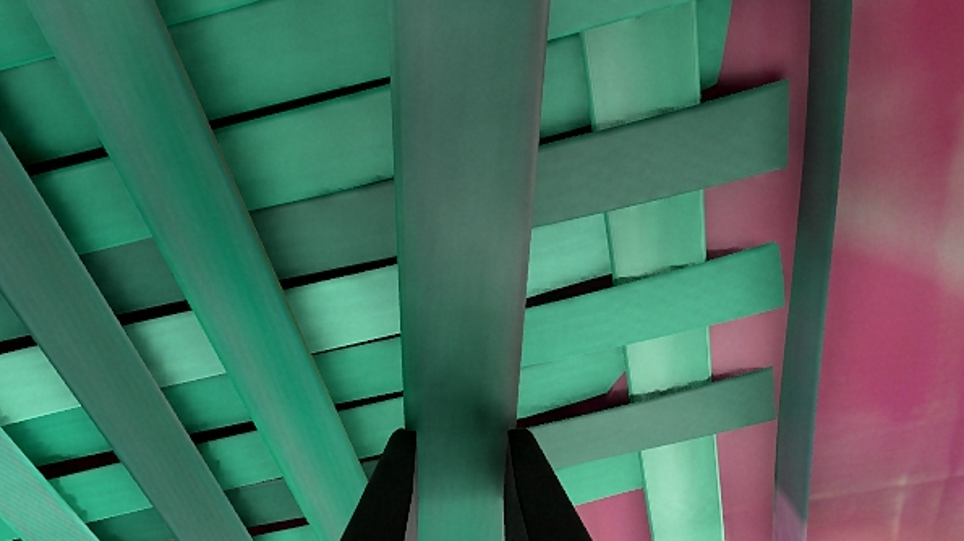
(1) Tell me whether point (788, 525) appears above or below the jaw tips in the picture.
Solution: below
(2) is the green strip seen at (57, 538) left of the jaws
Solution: yes
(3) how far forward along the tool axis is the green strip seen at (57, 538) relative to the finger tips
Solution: approx. 0.026 m
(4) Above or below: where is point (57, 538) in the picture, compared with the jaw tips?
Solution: below
